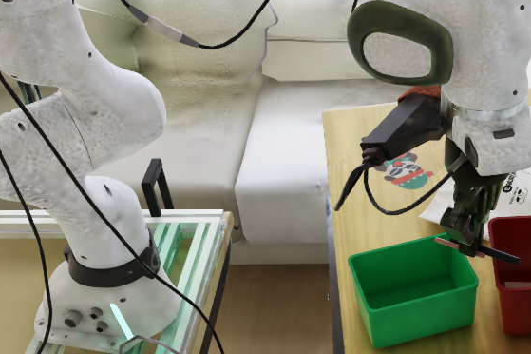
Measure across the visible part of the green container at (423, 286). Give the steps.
Real span ≈ 15.4 cm
Edges: (357, 304), (475, 274)
Span in the image = √((475 − 357)² + (304 − 274)²) = 122 px
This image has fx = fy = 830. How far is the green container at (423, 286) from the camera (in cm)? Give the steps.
Distance = focal length × real span ÷ span in the image = 830 × 15.4 ÷ 122 = 104.8 cm
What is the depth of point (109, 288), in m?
1.216
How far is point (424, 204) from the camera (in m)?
1.234
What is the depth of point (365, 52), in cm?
80.3
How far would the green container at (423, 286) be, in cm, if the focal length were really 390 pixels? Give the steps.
Distance = focal length × real span ÷ span in the image = 390 × 15.4 ÷ 122 = 49.2 cm
